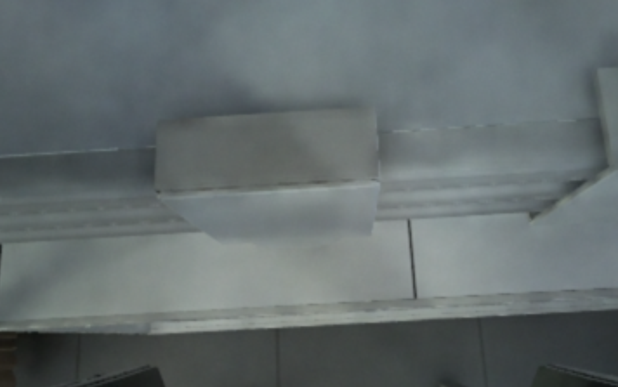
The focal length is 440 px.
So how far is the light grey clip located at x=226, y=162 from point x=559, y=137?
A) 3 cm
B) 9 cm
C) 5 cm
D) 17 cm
B
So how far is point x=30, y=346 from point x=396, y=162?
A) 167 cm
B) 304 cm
A
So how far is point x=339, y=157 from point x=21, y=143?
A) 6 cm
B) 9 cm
B
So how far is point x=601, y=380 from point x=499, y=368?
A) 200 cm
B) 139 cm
B
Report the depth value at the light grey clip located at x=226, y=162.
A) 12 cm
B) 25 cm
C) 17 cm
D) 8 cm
A
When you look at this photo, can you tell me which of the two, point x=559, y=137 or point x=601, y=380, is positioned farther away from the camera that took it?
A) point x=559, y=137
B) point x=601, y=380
A
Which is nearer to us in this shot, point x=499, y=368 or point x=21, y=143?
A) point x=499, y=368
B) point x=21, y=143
B
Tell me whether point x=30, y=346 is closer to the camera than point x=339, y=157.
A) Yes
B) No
B
